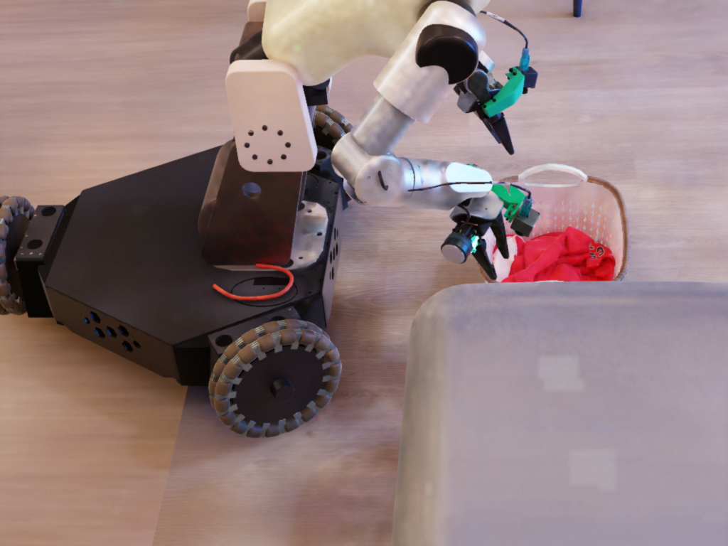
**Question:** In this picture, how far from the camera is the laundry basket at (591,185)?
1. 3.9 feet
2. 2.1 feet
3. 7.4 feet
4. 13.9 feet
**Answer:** 3.

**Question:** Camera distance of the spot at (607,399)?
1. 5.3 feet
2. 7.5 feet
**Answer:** 1.

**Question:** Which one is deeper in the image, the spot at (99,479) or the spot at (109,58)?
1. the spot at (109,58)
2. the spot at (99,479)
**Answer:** 1.

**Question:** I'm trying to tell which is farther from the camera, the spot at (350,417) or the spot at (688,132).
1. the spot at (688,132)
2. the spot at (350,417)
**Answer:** 1.

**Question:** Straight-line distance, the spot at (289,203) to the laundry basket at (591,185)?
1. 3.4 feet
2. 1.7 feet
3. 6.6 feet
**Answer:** 2.

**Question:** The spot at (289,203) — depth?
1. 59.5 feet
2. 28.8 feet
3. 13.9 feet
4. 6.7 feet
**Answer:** 4.

